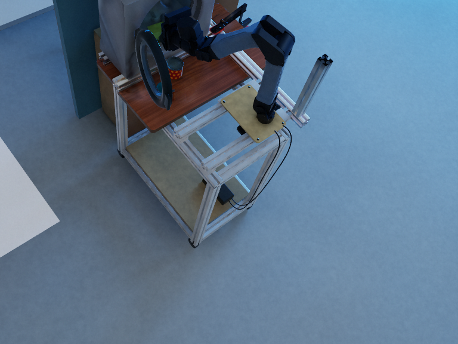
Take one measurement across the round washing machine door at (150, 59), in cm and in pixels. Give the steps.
Physical size ≈ 24.8 cm
Edges: (142, 29), (165, 108)
Apparent size = √((165 − 142)² + (108 − 29)²) = 82 px
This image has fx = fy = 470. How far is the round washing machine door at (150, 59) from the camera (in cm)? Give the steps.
Depth = focal length × physical size / apparent size = 470 × 24.8 / 82 = 142.1 cm
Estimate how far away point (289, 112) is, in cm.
174.8
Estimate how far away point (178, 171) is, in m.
2.279
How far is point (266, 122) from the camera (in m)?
1.675
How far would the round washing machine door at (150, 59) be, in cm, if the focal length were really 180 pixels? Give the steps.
Depth = focal length × physical size / apparent size = 180 × 24.8 / 82 = 54.4 cm
